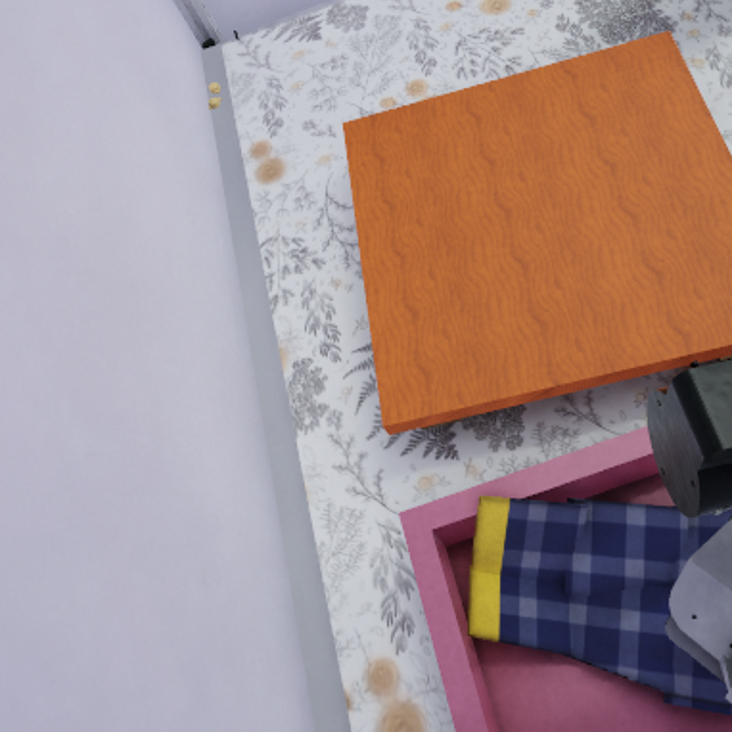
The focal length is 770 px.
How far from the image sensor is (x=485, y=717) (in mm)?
558

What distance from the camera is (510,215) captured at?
2.332ft

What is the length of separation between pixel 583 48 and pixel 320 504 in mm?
600

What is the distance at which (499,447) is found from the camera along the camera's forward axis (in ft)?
2.28

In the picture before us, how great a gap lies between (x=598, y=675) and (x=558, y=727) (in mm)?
47

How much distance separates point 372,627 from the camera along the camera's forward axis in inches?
26.00

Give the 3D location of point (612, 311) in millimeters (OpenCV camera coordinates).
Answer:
(209, -47, 639)

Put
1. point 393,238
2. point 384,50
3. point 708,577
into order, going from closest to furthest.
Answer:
point 708,577
point 393,238
point 384,50

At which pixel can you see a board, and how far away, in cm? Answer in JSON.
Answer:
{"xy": [470, 219], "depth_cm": 72.2}

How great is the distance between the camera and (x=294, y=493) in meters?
0.75

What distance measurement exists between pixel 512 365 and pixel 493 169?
214mm

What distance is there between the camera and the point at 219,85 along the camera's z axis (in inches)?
40.65

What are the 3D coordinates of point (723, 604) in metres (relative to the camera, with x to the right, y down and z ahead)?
(0.168, 0.111, 0.362)

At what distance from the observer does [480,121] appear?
30.38 inches

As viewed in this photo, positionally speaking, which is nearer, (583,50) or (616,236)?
(616,236)

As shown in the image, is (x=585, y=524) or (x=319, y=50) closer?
(x=585, y=524)

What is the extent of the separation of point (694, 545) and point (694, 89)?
0.43m

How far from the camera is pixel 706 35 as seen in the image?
829 millimetres
